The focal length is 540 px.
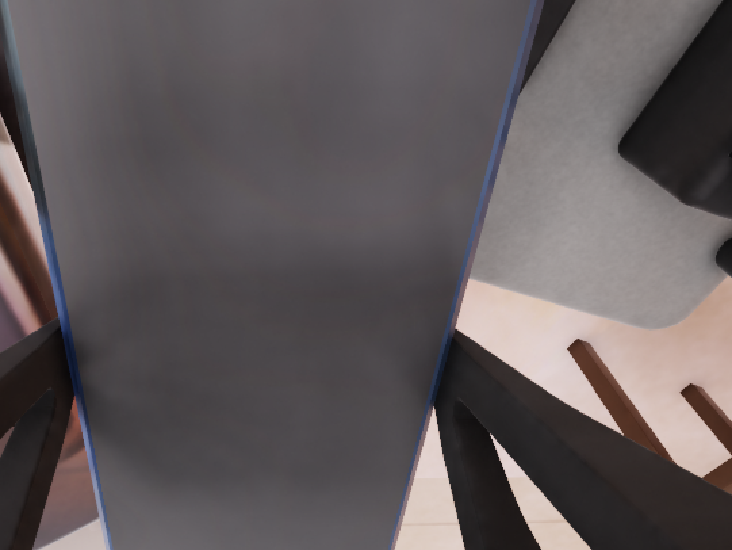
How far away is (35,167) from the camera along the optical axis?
0.076 metres

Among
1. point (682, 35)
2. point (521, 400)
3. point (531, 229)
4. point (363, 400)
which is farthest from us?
point (531, 229)

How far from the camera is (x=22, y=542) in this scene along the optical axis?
8.8cm

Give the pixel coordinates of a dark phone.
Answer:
(342, 49)

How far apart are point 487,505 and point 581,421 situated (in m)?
0.030

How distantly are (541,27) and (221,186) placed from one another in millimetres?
356

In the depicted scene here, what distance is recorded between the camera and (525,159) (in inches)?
17.41

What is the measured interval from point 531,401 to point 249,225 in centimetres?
5.1

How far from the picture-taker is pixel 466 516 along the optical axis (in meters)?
0.109

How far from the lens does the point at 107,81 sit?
70 millimetres

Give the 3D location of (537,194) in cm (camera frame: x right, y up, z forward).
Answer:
(13.0, 6.7, 46.4)

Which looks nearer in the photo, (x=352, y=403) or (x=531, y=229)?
(x=352, y=403)

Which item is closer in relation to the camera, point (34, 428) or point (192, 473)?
point (34, 428)

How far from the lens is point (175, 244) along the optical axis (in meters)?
0.088

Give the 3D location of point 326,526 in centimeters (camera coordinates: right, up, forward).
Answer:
(-1.2, -6.1, 14.2)

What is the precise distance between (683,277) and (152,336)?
0.538m

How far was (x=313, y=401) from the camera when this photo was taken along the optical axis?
11.5 centimetres

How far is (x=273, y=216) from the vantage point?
8.8cm
